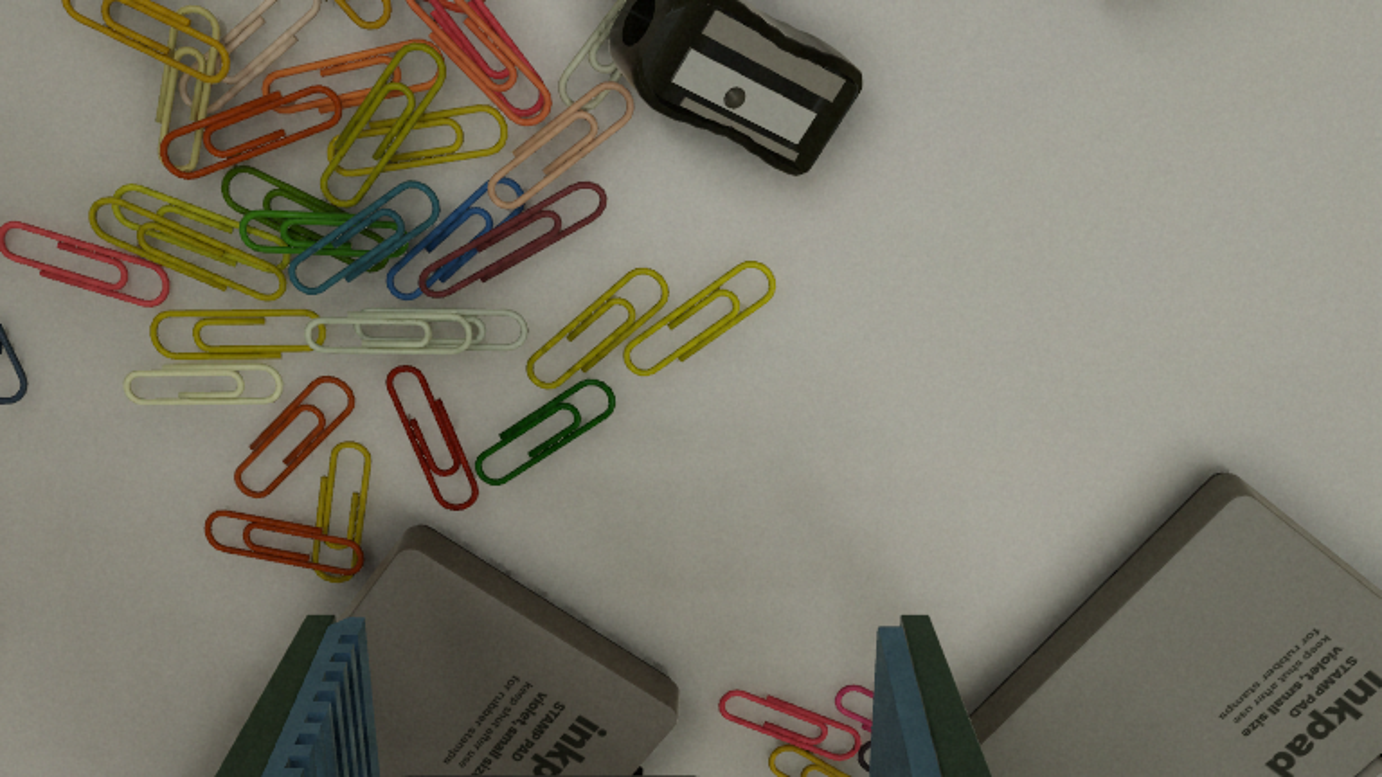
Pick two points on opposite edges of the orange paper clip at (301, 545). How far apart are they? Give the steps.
Actual size ≈ 2.9 cm
Endpoints: (203, 527), (363, 557)
Size in the image = √((363 − 203)² + (557 − 527)²) = 163 px
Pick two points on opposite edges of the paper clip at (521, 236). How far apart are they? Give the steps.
Actual size ≈ 3.4 cm
Endpoints: (423, 292), (604, 190)
Size in the image = √((604 − 423)² + (292 − 190)²) = 208 px
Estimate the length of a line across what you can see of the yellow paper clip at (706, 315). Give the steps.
Actual size ≈ 2.9 cm
Endpoints: (631, 370), (771, 269)
Size in the image = √((771 − 631)² + (370 − 269)²) = 173 px
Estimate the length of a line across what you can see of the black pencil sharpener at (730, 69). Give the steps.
Actual size ≈ 3.7 cm
Endpoints: (619, 14), (838, 124)
Size in the image = √((838 − 619)² + (124 − 14)²) = 245 px
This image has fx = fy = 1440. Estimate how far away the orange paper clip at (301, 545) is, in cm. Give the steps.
Distance = focal length × actual size ÷ size in the image = 1440 × 2.9 ÷ 163 = 25.6 cm
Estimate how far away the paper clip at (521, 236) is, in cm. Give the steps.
Distance = focal length × actual size ÷ size in the image = 1440 × 3.4 ÷ 208 = 23.5 cm
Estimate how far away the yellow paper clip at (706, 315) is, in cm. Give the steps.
Distance = focal length × actual size ÷ size in the image = 1440 × 2.9 ÷ 173 = 24.1 cm
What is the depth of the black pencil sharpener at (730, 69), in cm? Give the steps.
Distance = focal length × actual size ÷ size in the image = 1440 × 3.7 ÷ 245 = 21.7 cm
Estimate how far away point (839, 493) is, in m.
0.25
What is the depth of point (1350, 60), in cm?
22.4
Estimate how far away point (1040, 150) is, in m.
0.23
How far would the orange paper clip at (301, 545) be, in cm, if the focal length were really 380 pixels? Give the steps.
Distance = focal length × actual size ÷ size in the image = 380 × 2.9 ÷ 163 = 6.8 cm
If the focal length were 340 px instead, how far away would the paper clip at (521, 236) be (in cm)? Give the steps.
Distance = focal length × actual size ÷ size in the image = 340 × 3.4 ÷ 208 = 5.6 cm
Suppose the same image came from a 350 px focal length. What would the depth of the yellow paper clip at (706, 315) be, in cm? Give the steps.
Distance = focal length × actual size ÷ size in the image = 350 × 2.9 ÷ 173 = 5.9 cm
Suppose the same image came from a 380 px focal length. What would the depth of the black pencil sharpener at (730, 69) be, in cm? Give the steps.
Distance = focal length × actual size ÷ size in the image = 380 × 3.7 ÷ 245 = 5.7 cm
